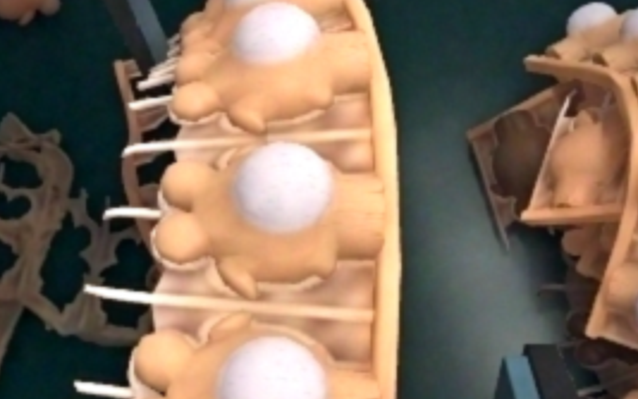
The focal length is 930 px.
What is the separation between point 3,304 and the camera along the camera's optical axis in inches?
16.76

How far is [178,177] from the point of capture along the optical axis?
0.188 meters

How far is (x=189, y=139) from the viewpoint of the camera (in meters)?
0.202

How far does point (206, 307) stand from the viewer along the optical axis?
178 mm

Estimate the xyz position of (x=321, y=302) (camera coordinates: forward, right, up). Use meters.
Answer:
(0.180, 0.000, -0.020)

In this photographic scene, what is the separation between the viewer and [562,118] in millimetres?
383

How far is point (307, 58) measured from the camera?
0.202 meters

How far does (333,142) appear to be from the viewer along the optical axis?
0.199m

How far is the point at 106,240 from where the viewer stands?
433 mm

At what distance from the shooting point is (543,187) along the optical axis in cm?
37.2
